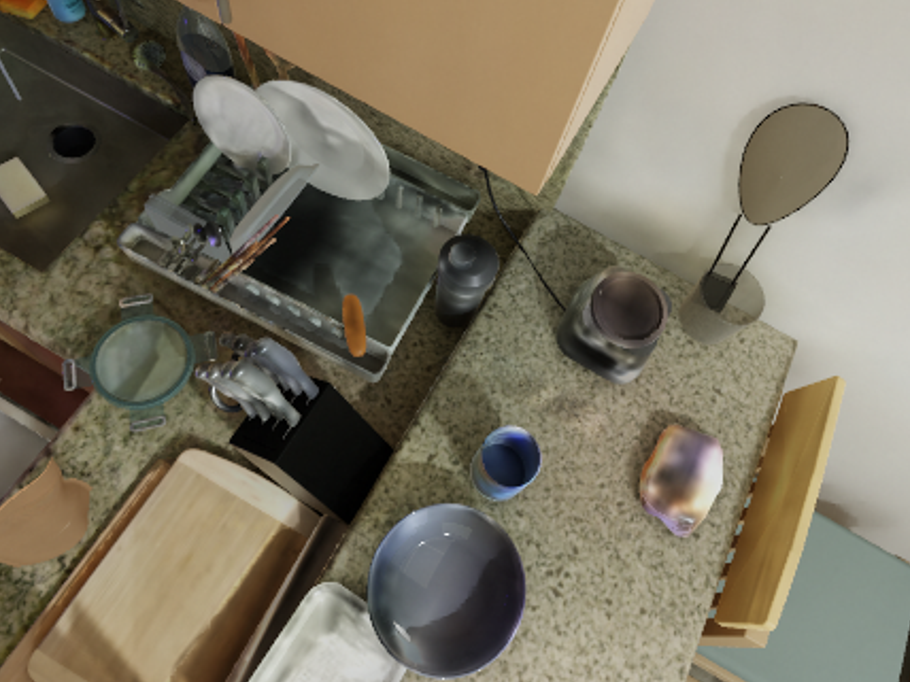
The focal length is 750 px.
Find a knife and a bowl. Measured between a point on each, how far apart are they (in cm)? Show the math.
Knife: pixel (262, 387), depth ≈ 95.1 cm
Bowl: pixel (477, 587), depth ≈ 104.2 cm
Difference in the image plane ≈ 39.9 cm
Depth difference = 104.2 - 95.1 = 9.1 cm
Distance = sqrt(difference in the image plane^2 + depth difference^2) = sqrt(39.9^2 + 9.1^2) = 40.9 cm
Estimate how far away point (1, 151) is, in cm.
152.0
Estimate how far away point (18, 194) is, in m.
1.459
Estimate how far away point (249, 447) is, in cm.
101.4
